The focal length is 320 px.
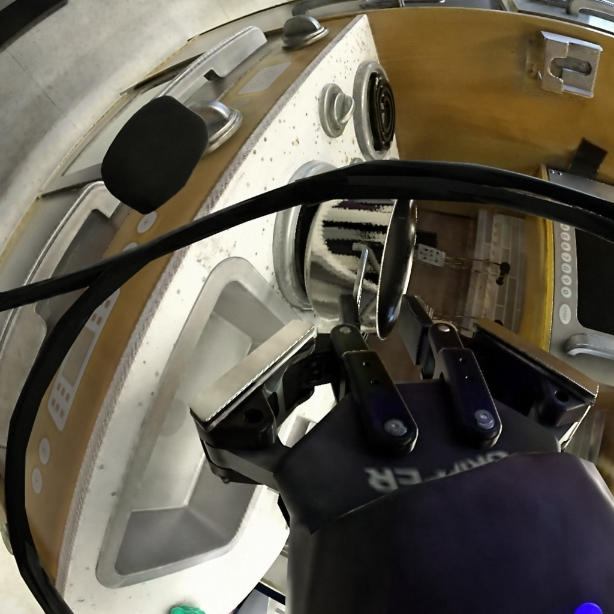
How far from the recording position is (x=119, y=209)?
231mm

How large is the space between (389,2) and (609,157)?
0.379 m

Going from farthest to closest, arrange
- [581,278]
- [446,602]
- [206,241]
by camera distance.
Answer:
[581,278] > [206,241] > [446,602]

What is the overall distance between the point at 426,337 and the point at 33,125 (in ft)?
2.376

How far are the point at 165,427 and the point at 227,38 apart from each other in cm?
42.7

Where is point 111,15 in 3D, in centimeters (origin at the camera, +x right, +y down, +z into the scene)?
(-44.0, -65.7, 39.9)

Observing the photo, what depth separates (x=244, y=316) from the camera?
270mm

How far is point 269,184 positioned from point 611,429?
51.5 centimetres

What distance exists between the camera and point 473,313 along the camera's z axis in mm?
440

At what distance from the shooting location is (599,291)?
269 mm

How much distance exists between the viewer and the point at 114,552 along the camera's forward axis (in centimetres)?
13.0

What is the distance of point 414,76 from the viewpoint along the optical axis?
332 mm

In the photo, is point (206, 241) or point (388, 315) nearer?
point (206, 241)

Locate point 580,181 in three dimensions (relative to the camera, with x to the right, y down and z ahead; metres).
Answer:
(0.404, -0.186, 0.322)

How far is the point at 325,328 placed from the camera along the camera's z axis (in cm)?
13.7

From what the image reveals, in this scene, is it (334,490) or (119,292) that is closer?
(334,490)

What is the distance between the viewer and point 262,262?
0.221 metres

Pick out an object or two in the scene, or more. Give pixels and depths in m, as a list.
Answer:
- oven knob (294, 28): 0.253 m
